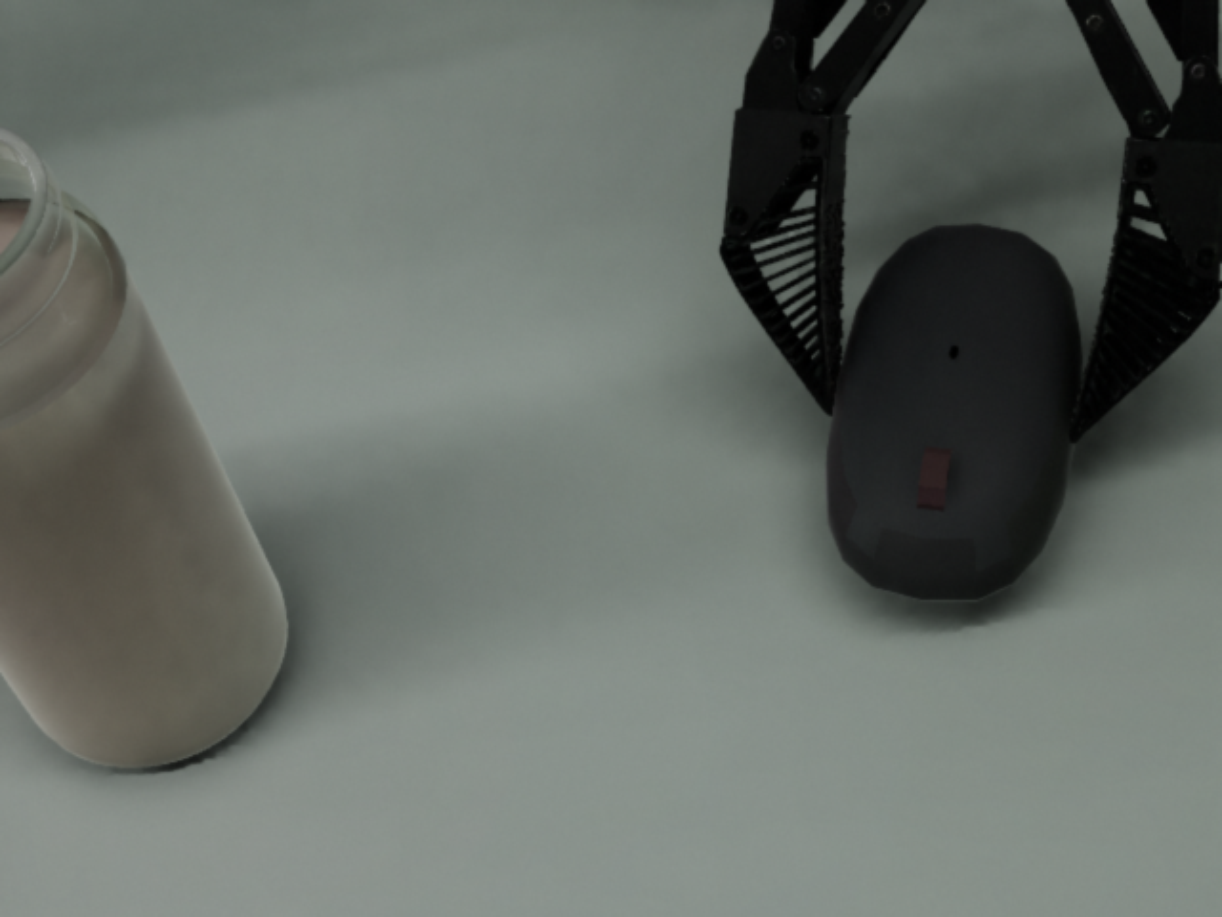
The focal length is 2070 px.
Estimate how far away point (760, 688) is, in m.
0.510
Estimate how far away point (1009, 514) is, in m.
0.490
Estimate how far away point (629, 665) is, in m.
0.520
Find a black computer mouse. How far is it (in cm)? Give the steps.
Location: (984, 484)
Edges: (834, 395), (1068, 430)
Span in the image = √((1068 − 834)² + (430 − 395)²) = 237 px
Physical span ≈ 5.8 cm
Distance from the camera = focal length × physical span ÷ span in the image = 2070 × 5.8 ÷ 237 = 50.7 cm
